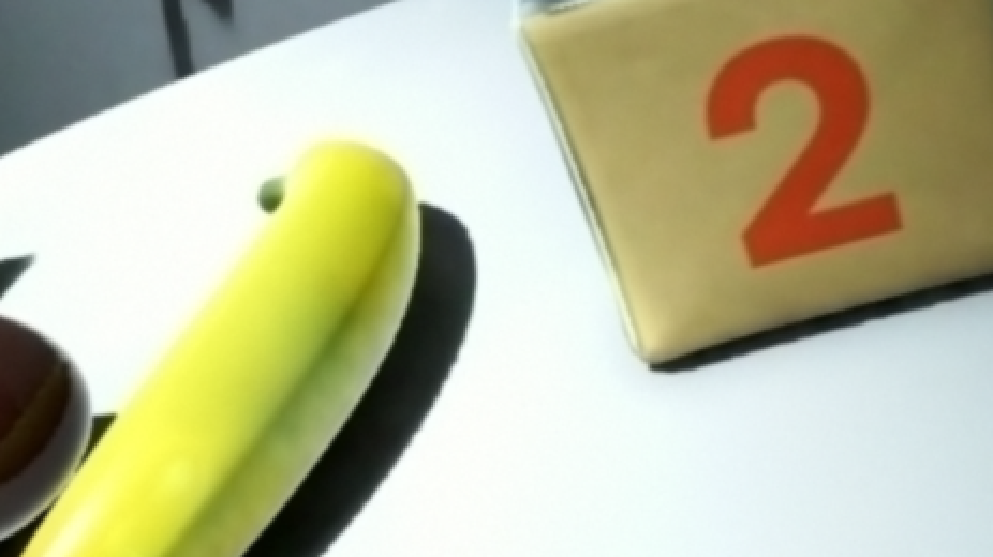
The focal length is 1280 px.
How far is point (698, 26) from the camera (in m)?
0.214
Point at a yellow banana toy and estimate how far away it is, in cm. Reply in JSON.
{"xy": [236, 446], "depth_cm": 23.2}
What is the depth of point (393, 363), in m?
0.286
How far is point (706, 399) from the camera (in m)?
0.238
